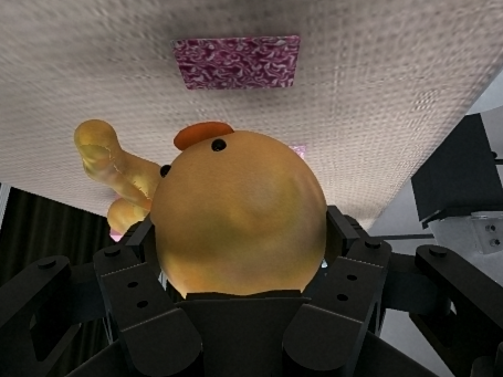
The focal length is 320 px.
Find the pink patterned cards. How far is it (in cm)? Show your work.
Pixel: (221, 59)
Endpoints: (178, 65), (296, 61)
Size in pixels = sqrt((296 - 178)^2 + (65 - 61)^2) = 118 px
True size: about 8.7 cm
Distance from the camera = focal length * true size / size in pixels = 320 * 8.7 / 118 = 23.6 cm
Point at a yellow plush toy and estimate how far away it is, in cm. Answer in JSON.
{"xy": [239, 229], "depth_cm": 11.2}
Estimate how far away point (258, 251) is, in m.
0.113
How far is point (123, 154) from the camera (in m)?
0.162
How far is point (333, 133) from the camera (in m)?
0.347
